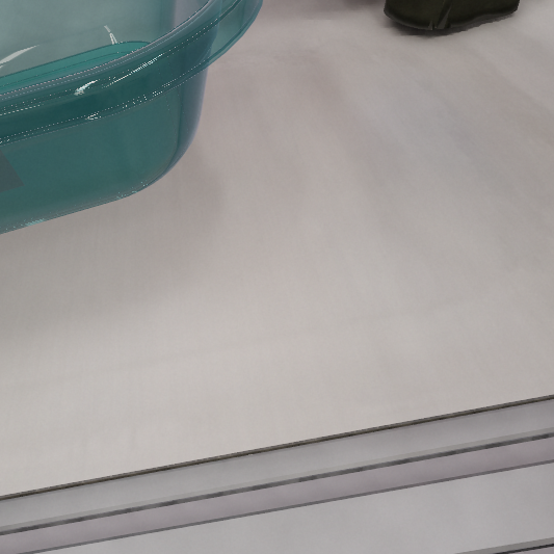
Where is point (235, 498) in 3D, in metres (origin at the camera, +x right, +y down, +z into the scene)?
(-0.017, 0.079, 0.186)

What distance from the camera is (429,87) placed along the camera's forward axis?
0.330 metres

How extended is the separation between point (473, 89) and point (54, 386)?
0.304 m

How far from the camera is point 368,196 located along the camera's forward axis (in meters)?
0.270

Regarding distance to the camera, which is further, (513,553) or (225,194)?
(225,194)

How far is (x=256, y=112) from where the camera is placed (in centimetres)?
33.3

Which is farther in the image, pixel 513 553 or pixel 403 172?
pixel 403 172

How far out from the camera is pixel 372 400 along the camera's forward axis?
0.201 metres

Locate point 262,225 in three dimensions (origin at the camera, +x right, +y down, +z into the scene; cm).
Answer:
(-0.9, -2.9, 26.4)

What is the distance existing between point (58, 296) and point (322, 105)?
0.214 m

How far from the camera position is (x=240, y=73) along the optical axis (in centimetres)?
37.1

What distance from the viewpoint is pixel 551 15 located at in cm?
37.3

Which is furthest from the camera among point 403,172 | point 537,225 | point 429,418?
point 403,172

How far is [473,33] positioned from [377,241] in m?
0.224

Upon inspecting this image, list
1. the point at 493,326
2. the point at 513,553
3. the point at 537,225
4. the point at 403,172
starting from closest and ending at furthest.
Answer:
the point at 513,553
the point at 493,326
the point at 537,225
the point at 403,172

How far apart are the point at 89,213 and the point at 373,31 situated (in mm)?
274

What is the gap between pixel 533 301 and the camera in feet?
0.732

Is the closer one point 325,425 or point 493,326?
point 325,425

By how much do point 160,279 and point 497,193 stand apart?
178 millimetres

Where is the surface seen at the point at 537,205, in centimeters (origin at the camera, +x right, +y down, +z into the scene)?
(12.4, -3.7, 25.7)

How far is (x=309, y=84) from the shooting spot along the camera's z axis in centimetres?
34.9

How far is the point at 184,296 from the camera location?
23.8cm

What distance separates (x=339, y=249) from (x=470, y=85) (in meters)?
0.166
